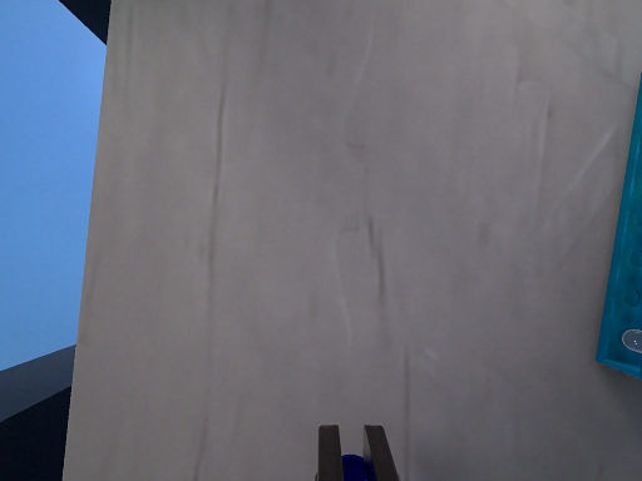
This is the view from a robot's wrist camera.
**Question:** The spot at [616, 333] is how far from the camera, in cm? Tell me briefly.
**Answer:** Relative to the camera, the spot at [616, 333] sits at a depth of 19.4 centimeters.

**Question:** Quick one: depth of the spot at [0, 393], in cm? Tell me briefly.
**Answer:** The spot at [0, 393] lies at roughly 36.8 centimeters from the camera.

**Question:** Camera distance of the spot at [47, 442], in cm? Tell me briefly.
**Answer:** In camera coordinates, the spot at [47, 442] has a depth of 37.1 centimeters.

